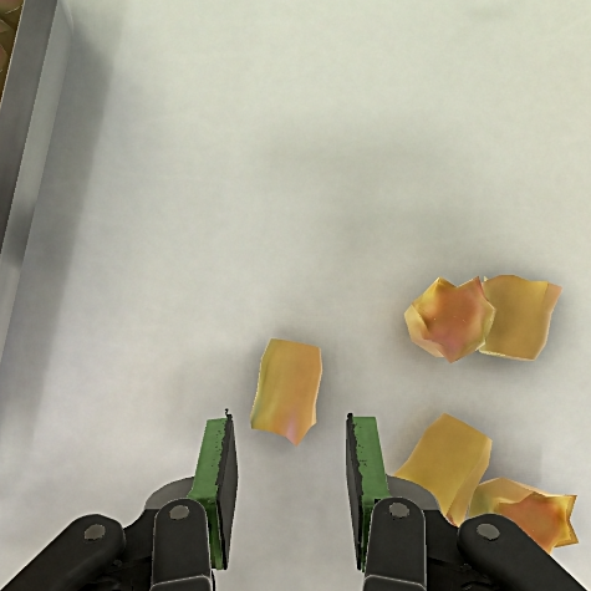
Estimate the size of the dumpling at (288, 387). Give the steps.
Physical size: about 3.7 cm
Endpoints: (279, 434), (297, 342)
Apparent size = sqrt((297 - 279)^2 + (434 - 342)^2) = 94 px
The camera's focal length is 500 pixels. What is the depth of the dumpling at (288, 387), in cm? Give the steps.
Distance = focal length * physical size / apparent size = 500 * 3.7 / 94 = 19.7 cm
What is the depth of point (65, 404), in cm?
23.0
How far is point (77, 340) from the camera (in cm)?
23.1
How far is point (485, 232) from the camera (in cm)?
22.7
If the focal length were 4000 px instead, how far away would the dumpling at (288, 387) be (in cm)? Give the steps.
Distance = focal length * physical size / apparent size = 4000 * 3.7 / 94 = 157.4 cm
